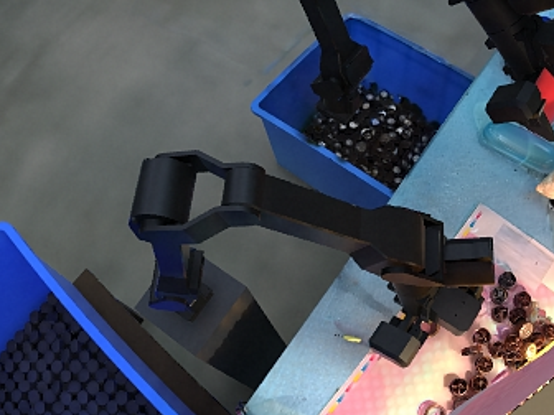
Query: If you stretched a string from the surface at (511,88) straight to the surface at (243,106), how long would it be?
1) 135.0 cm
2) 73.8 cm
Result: 1
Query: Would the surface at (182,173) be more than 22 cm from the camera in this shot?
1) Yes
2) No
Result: 1
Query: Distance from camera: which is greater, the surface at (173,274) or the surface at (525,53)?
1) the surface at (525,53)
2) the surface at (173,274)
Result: 2
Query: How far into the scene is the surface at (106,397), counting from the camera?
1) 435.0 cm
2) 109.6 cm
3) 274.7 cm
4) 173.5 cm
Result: 2
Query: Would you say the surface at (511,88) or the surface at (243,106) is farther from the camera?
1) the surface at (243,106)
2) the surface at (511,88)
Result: 1
